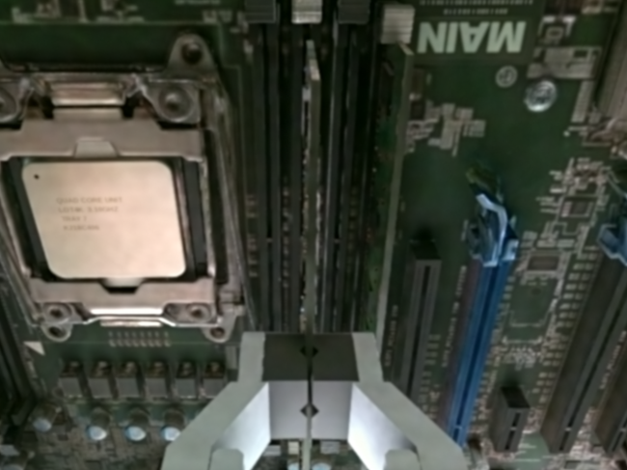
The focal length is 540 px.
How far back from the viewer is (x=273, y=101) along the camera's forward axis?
0.460 feet

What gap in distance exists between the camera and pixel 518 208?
0.166 metres

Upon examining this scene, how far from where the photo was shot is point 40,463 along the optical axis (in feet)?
0.728

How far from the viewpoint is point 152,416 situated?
0.685 feet

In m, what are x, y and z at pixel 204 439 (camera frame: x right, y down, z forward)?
(-0.019, 0.036, 0.095)

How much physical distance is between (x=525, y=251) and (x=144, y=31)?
0.130 m

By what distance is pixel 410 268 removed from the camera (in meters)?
0.169

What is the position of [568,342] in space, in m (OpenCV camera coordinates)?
(0.090, 0.038, 0.194)

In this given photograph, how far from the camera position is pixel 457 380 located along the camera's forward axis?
7.42 inches

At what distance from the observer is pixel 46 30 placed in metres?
0.134

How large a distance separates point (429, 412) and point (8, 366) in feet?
0.519

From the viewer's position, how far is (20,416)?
191mm

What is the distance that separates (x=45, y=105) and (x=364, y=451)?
4.69 inches

